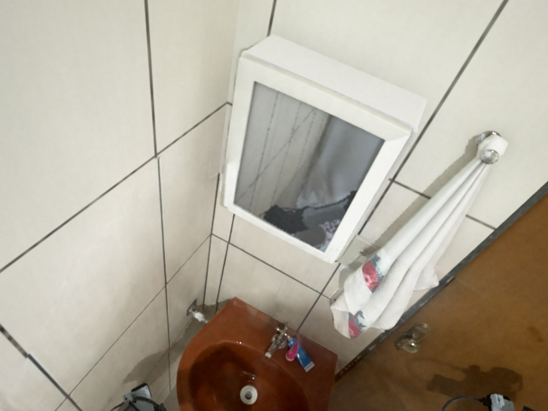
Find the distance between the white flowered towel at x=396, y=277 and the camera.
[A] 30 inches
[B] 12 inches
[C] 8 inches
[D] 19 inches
[A] 30 inches
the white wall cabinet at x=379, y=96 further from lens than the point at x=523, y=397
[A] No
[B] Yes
[A] No
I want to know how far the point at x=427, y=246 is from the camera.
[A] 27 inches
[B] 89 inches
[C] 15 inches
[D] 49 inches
[A] 27 inches
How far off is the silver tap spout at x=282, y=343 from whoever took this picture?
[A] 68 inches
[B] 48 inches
[B] 48 inches
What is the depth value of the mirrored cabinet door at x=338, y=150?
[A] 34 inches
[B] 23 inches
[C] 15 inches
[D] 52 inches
[B] 23 inches
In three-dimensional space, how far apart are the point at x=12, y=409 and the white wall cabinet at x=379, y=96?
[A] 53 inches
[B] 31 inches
[B] 31 inches
